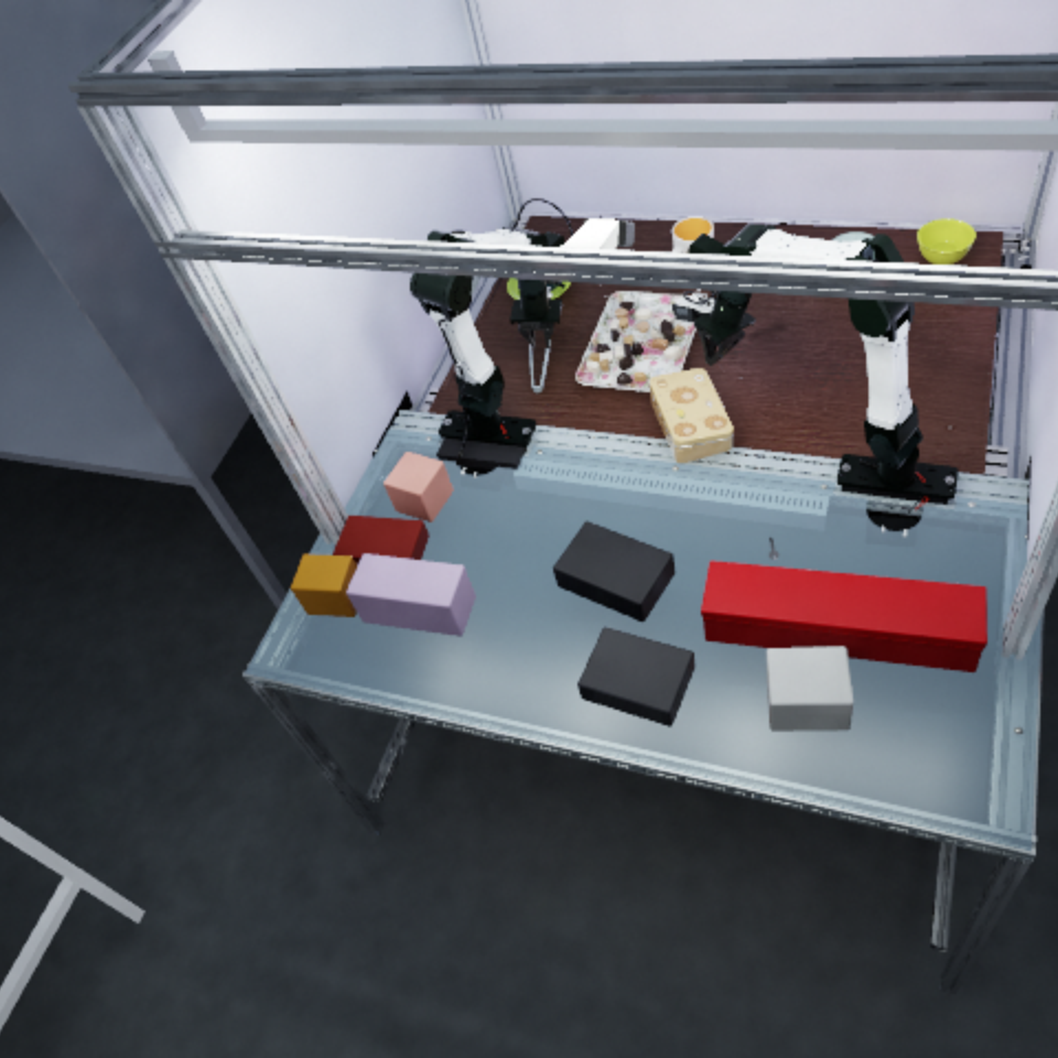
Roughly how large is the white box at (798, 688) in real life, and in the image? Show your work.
Real size ≈ 12.4 cm
Edge pixels: (767, 688), (853, 688)
Size in pixels = 853 − 767 = 86 px
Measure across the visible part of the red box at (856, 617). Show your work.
Real size ≈ 42.1 cm
Edge pixels: (703, 603), (986, 630)
Size in pixels = √((986 − 703)² + (630 − 603)²) = 284 px
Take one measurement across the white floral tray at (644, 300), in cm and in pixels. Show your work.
Real size ≈ 21.4 cm
Edge pixels: (593, 335), (689, 346)
Size in pixels = √((689 − 593)² + (346 − 335)²) = 97 px
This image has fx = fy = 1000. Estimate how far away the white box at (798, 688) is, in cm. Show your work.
Depth = focal length × real size / size in pixels = 1000 × 12.4 / 86 = 144.2 cm
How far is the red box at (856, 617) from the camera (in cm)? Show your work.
Depth = focal length × real size / size in pixels = 1000 × 42.1 / 284 = 148.2 cm
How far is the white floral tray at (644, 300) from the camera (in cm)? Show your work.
Depth = focal length × real size / size in pixels = 1000 × 21.4 / 97 = 220.6 cm
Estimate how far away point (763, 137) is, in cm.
113.6
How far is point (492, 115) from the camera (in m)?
2.375
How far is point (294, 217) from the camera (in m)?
1.734
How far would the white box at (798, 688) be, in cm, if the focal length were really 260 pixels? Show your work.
Depth = focal length × real size / size in pixels = 260 × 12.4 / 86 = 37.5 cm
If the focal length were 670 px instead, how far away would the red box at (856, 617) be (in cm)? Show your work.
Depth = focal length × real size / size in pixels = 670 × 42.1 / 284 = 99.3 cm
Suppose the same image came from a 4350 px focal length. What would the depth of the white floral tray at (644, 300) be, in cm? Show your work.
Depth = focal length × real size / size in pixels = 4350 × 21.4 / 97 = 959.7 cm
